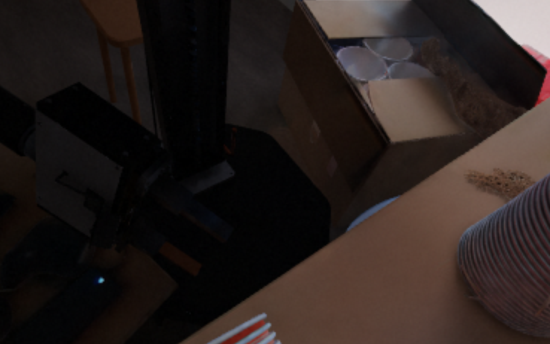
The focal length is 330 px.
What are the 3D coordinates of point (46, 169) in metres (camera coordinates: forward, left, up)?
(0.286, 0.202, 0.002)

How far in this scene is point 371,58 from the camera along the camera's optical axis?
1121 millimetres

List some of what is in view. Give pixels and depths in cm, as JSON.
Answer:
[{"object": "cardboard box", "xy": [500, 70], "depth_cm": 100.2}, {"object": "black power bank", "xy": [79, 298], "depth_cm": 49.9}]

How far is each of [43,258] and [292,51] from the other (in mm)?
1063

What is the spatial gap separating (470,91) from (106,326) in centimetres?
104.4

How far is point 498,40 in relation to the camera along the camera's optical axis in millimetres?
943

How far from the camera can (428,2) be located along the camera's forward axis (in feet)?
4.060

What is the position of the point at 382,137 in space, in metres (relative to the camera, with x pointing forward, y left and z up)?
(0.868, -0.271, 0.083)

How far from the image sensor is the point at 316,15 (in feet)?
3.833

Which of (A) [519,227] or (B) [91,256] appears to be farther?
(B) [91,256]

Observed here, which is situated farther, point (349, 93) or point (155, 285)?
point (349, 93)

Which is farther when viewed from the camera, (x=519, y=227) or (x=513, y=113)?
(x=513, y=113)

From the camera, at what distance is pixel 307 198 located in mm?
893

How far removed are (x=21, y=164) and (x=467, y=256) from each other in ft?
2.658

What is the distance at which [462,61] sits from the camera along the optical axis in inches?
46.31

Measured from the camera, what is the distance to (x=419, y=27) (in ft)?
4.056

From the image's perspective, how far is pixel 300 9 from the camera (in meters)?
1.193

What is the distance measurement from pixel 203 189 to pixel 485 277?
0.622 metres
